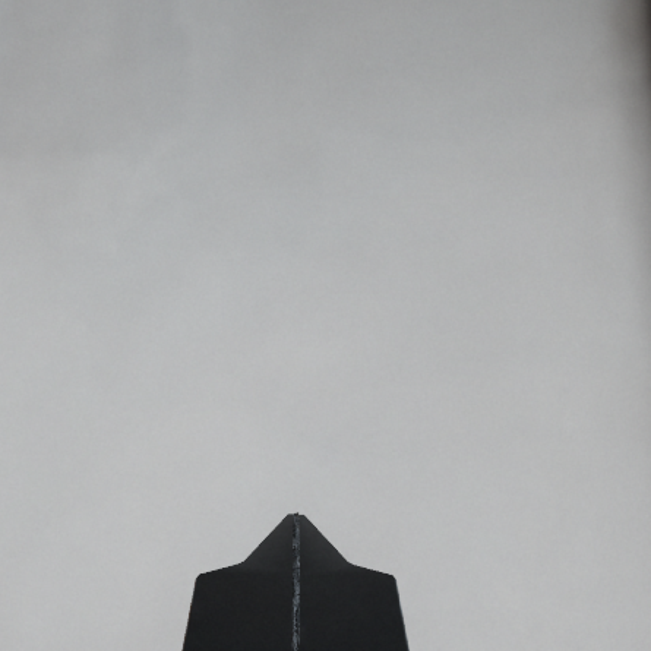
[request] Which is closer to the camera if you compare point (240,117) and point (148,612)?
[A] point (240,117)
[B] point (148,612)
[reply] B
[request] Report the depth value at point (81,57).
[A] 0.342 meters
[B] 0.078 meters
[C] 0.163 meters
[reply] A
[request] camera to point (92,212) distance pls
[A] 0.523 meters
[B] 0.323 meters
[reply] B
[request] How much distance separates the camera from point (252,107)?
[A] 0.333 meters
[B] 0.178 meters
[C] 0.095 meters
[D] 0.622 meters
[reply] A
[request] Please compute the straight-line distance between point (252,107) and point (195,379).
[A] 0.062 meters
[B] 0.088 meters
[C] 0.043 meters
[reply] B
